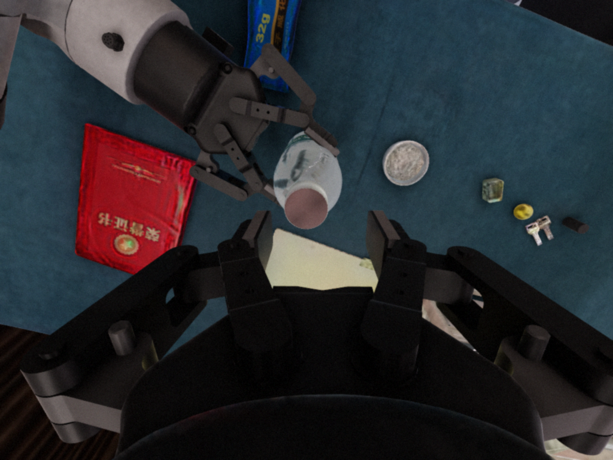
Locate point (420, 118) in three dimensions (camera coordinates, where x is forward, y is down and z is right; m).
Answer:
(0.382, -0.146, 0.149)

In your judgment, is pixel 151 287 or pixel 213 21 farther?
pixel 213 21

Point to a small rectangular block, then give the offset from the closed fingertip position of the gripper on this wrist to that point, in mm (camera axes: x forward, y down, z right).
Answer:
[490,191], offset (247, -52, 247)

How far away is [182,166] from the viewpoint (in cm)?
40.4

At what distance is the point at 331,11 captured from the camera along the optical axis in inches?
13.23

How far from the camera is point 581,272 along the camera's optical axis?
0.473 metres

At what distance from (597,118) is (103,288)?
0.777 m

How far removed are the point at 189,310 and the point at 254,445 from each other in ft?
0.303

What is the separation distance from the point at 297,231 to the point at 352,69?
0.761 ft

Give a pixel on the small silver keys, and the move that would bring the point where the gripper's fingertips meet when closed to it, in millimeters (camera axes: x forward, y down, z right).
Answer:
(538, 241), offset (293, 18, 349)

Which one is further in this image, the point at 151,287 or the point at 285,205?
the point at 285,205

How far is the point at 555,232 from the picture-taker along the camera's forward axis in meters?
0.445

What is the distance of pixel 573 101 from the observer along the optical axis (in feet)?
1.215

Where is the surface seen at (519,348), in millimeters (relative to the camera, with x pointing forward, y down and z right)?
(74, 30, 54)

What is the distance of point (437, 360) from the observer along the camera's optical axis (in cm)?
6.4

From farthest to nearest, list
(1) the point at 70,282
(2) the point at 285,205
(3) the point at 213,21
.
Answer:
(1) the point at 70,282 → (3) the point at 213,21 → (2) the point at 285,205

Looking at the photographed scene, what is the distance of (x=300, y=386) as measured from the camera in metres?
0.059

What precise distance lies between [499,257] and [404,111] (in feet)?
0.921

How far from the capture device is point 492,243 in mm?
454

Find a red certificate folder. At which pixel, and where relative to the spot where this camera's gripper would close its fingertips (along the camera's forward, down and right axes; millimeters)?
(114, 173), offset (255, -79, -276)
